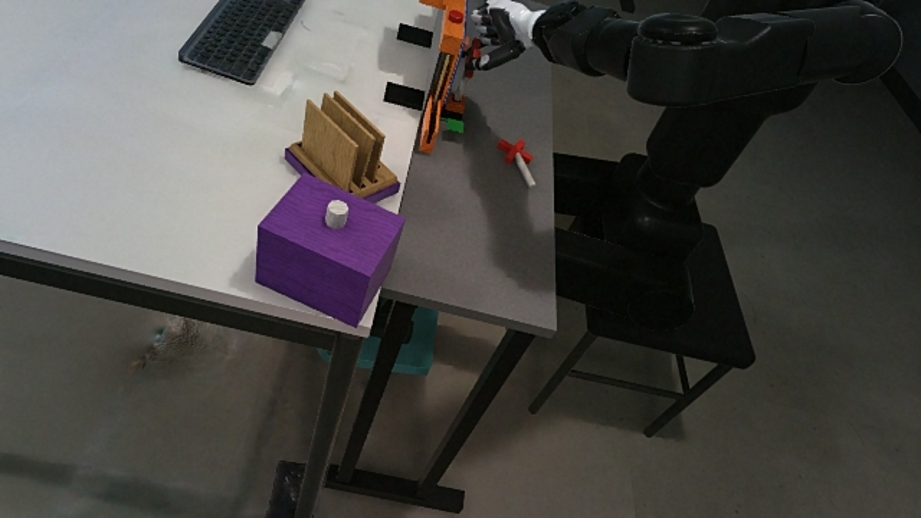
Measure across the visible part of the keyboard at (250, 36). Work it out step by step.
Real span ≈ 13.5 cm
Edges: (210, 11), (274, 51)
Span in the image = √((274 − 210)² + (51 − 11)²) = 75 px
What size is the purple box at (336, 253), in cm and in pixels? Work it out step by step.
Real span ≈ 17.0 cm
Edges: (263, 219), (386, 276)
Span in the image = √((386 − 263)² + (276 − 219)²) = 136 px
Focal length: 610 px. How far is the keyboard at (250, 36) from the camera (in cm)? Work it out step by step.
Depth = focal length × real span ÷ span in the image = 610 × 13.5 ÷ 75 = 109.8 cm
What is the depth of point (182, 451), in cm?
133.1
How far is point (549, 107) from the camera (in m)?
1.210
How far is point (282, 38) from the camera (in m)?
1.100
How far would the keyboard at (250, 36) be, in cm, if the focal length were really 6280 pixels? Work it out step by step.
Depth = focal length × real span ÷ span in the image = 6280 × 13.5 ÷ 75 = 1130.4 cm
